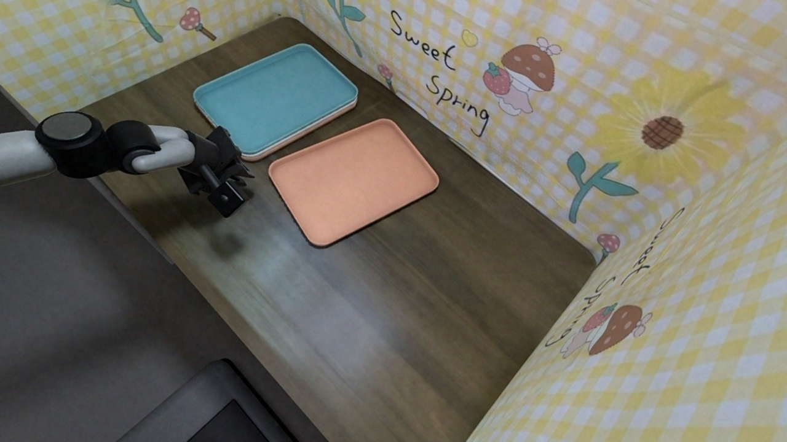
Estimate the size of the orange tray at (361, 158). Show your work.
True size ≈ 30.6 cm
Edges: (289, 208), (414, 146)
Apparent size = √((414 - 289)² + (208 - 146)²) = 140 px
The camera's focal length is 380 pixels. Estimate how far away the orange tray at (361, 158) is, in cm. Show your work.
Distance = focal length × true size / apparent size = 380 × 30.6 / 140 = 83.1 cm
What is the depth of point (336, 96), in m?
0.872
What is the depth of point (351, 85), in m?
0.880
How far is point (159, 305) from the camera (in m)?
1.327
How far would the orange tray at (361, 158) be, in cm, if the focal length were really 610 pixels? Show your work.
Distance = focal length × true size / apparent size = 610 × 30.6 / 140 = 133.3 cm
